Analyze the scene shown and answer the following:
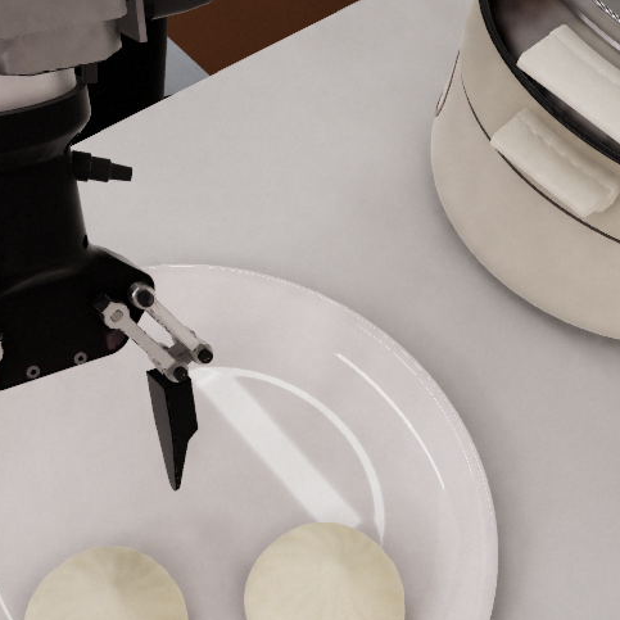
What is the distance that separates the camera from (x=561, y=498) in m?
0.604

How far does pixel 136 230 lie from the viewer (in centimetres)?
66.3

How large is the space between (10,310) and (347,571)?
208 mm

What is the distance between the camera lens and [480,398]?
63.7cm

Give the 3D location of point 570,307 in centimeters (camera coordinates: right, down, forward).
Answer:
(16.9, -0.1, 66.2)

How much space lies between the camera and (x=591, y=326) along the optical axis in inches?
26.44

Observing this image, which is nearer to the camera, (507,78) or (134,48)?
(507,78)

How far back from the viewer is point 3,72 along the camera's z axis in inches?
11.30

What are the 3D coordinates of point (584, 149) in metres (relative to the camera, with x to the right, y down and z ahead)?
(0.153, -0.089, 0.576)

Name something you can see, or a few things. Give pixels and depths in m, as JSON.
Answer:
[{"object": "cream electric pot", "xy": [506, 243], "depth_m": 0.661}]

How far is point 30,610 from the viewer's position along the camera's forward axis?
0.468 m

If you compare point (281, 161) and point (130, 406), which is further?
point (281, 161)

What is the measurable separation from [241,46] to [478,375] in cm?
143.7

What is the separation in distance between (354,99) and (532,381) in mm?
267

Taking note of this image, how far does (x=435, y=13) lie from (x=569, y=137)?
330mm

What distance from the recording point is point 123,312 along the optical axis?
0.404 meters

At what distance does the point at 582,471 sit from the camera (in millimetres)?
619

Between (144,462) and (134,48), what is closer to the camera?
(144,462)
